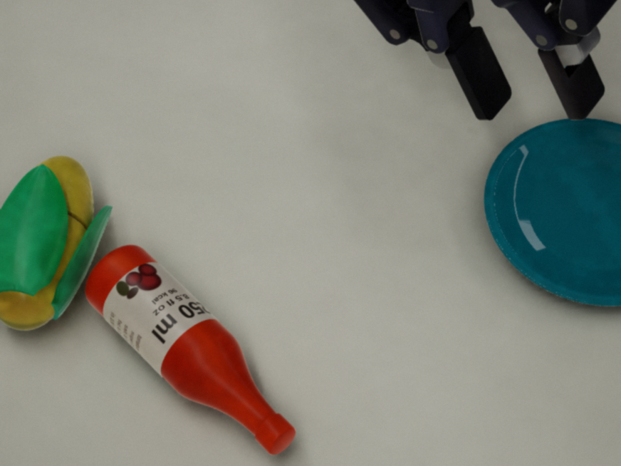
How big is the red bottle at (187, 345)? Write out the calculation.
True size ≈ 11.1 cm
Opposite edges: (101, 259), (287, 446)
Size in pixels = √((287 - 101)² + (446 - 259)²) = 264 px
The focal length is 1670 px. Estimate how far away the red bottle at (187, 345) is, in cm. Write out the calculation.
Depth = focal length · true size / size in pixels = 1670 · 11.1 / 264 = 70.2 cm
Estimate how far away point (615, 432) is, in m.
0.68
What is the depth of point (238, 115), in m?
0.78
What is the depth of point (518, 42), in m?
0.82
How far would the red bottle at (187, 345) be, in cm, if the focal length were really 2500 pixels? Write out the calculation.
Depth = focal length · true size / size in pixels = 2500 · 11.1 / 264 = 105.1 cm
